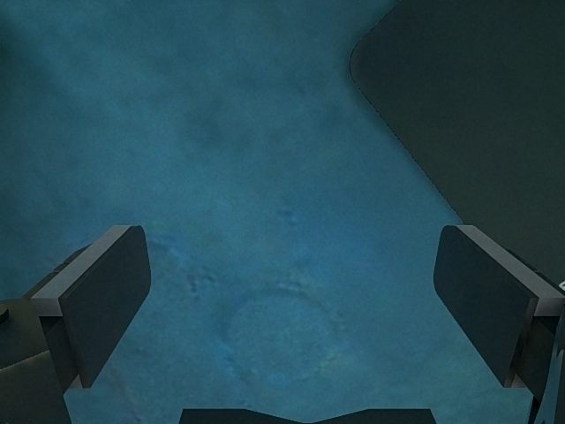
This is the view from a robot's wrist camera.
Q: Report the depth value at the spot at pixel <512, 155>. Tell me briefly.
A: Maybe 200 millimeters.
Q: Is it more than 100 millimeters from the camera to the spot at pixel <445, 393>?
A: yes
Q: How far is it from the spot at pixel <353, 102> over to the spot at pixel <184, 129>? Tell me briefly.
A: 91 millimeters or so.
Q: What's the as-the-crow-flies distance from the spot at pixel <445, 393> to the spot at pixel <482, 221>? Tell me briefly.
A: Approximately 148 millimeters.
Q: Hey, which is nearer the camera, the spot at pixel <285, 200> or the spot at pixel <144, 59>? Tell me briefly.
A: The closer one is the spot at pixel <144, 59>.
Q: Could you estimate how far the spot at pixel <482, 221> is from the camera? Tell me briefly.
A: 215 millimeters from the camera.
